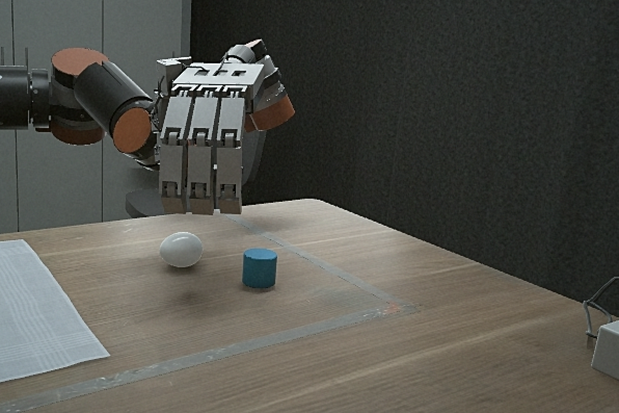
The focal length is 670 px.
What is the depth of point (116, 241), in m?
0.987
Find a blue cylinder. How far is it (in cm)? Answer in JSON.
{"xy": [254, 259], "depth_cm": 83.1}
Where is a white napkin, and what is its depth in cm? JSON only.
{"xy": [19, 316], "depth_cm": 72.7}
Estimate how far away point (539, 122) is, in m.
2.143
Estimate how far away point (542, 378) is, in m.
0.656
